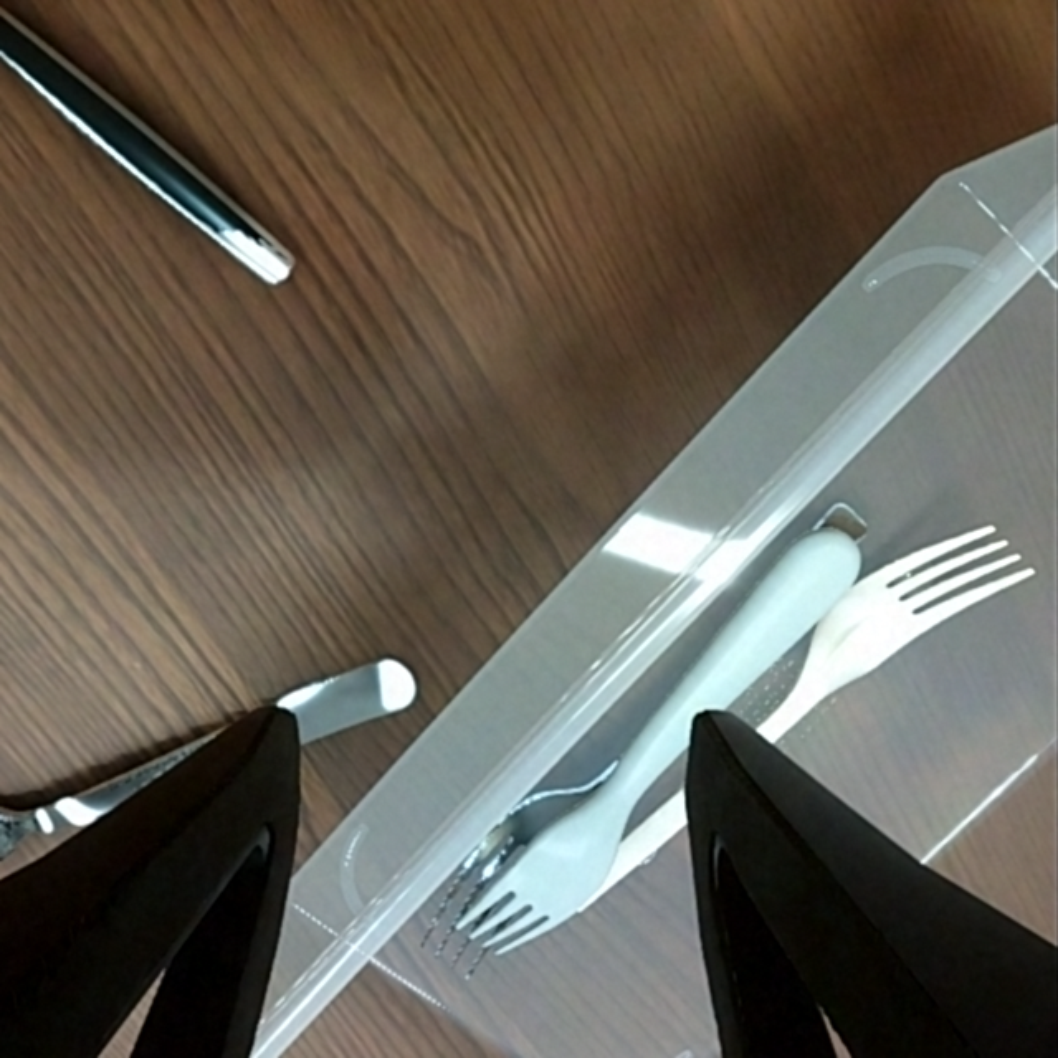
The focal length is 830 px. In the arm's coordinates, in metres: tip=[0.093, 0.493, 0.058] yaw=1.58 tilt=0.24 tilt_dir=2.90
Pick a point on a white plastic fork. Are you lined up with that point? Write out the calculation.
White plastic fork: at (554, 867)
Where the gripper would land: (479, 493)
Gap right in the image ≈ 0.020 m
Gap up in the image ≈ -0.099 m
Image right, in the arm's axes = (cos(yaw), sin(yaw)) = (cos(1.58), sin(1.58)) = (-0.009, 1.000)
Image up, in the arm's axes = (-sin(yaw), cos(yaw)) = (-1.000, -0.009)
Move = gap right × image right + gap up × image up = 0.020 × (-0.009, 1.000) + (-0.099) × (-1.000, -0.009) = (0.099, 0.021) m
New position = tip + move = (0.093, 0.493) + (0.099, 0.021) = (0.192, 0.514) m
Distance to move = √(0.099² + 0.021²) = 0.101 m
Lined up (within 0.02 m)? 0.101 ≥ 0.02, so no
